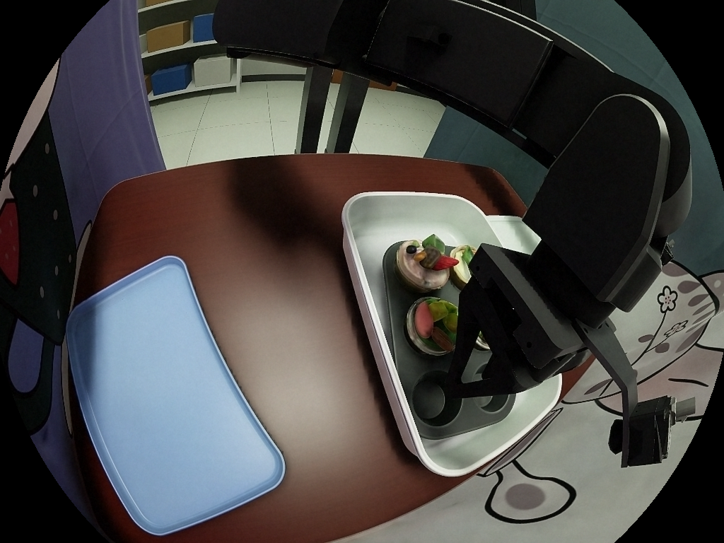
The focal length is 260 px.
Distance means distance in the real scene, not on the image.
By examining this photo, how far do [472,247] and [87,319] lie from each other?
0.571 meters

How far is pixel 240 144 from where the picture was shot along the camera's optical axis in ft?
5.049

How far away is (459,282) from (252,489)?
14.14 inches

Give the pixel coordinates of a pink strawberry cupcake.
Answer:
(421, 261)

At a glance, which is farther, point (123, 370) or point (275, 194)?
point (275, 194)

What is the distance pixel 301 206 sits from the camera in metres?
0.386

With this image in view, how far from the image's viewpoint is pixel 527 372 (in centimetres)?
9.6

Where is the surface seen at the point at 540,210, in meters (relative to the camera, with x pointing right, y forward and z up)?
(0.079, 0.092, 0.027)

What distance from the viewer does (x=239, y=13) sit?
110mm

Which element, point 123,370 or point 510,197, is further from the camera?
point 510,197

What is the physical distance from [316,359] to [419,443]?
0.146 meters

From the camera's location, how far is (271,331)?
0.915 ft

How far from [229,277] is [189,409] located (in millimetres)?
170

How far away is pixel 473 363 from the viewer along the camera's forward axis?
28.7 cm

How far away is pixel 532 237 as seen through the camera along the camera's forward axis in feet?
1.706

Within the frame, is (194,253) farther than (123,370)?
Yes

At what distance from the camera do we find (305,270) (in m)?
0.332

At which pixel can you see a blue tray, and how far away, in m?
(153, 373), 0.207 m

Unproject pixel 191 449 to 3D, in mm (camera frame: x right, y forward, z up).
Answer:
(-180, 181, -188)
